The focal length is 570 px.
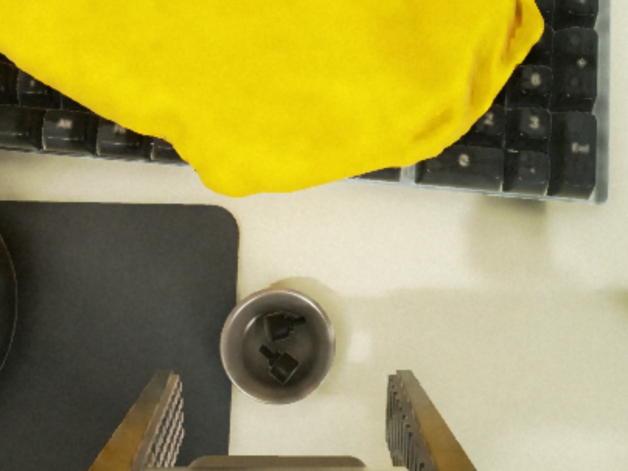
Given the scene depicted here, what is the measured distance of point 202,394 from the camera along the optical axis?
0.224 m

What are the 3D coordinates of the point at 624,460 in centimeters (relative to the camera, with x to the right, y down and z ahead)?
(12.0, 8.7, 22.8)

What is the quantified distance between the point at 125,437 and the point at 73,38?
149 mm

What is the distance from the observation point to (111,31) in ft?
0.683

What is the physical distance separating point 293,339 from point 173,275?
0.057 meters

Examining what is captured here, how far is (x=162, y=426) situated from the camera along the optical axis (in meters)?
0.148

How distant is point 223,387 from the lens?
0.740ft

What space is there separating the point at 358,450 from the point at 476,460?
0.046 m

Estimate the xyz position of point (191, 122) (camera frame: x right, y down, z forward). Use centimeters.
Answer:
(-4.4, -4.1, 20.1)

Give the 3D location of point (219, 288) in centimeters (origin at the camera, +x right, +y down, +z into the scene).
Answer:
(-4.0, 2.2, 23.7)

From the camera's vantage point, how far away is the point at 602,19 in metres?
0.259

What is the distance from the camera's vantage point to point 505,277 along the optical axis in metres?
0.247

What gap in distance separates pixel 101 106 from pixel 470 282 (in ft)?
0.549

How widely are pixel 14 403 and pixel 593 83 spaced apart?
0.269m

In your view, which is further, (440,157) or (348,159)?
(440,157)

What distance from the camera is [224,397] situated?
0.225m

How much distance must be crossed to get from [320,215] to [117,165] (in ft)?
0.313

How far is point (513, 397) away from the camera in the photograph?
0.233m

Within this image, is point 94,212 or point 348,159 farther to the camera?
point 94,212

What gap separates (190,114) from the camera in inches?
7.91
